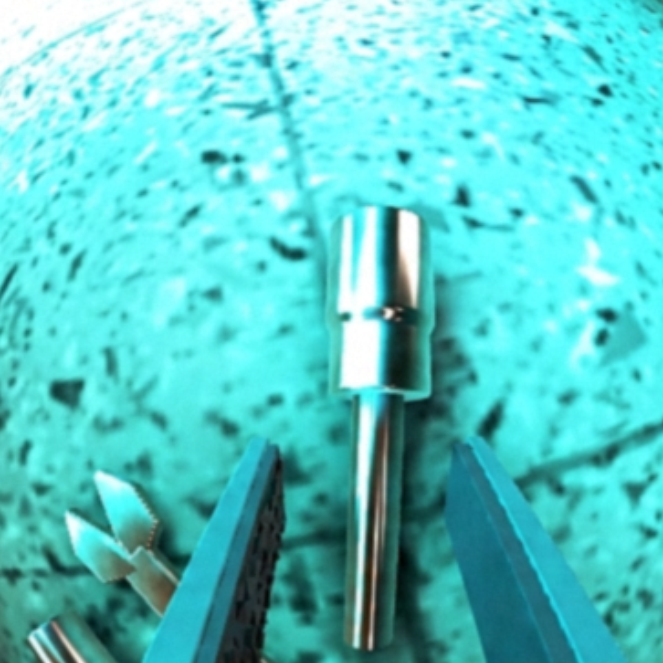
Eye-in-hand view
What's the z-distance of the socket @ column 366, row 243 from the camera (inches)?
approx. 3.6 in

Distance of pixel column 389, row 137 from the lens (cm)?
approx. 13.2 cm

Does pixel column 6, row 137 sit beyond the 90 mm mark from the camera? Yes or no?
yes

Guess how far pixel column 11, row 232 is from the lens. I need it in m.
approx. 0.138 m

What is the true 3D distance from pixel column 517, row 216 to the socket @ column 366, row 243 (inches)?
approx. 2.4 in

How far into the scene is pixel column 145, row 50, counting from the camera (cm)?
approx. 16.7 cm

